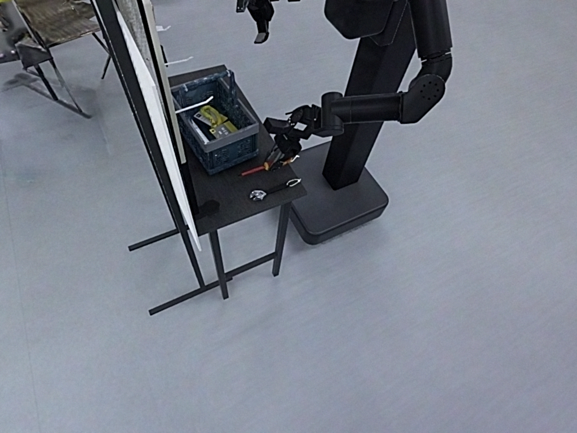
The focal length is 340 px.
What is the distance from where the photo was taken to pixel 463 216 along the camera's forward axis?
7.417ft

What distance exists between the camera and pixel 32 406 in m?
1.50

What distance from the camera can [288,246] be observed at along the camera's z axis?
202.5cm

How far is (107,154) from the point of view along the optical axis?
226.0cm

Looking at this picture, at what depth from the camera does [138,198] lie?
210.2 cm

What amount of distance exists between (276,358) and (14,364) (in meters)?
1.22

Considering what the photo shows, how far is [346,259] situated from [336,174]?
50.5 centimetres

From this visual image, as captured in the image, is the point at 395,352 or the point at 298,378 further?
the point at 395,352

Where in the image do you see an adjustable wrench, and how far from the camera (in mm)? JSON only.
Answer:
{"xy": [259, 197], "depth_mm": 1144}

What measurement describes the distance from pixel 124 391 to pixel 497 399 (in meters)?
1.80

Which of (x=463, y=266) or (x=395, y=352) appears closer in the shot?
(x=395, y=352)

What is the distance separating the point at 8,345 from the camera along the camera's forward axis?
1614 mm

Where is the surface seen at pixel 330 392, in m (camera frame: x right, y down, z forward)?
(0.201, 0.845, 1.636)

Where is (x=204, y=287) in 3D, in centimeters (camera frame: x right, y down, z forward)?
(-43.8, 37.0, 178.5)

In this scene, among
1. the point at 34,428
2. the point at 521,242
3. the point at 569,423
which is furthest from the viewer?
the point at 521,242

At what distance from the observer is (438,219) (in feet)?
7.32

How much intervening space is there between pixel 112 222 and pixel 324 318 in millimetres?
1335

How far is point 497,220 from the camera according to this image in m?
2.27
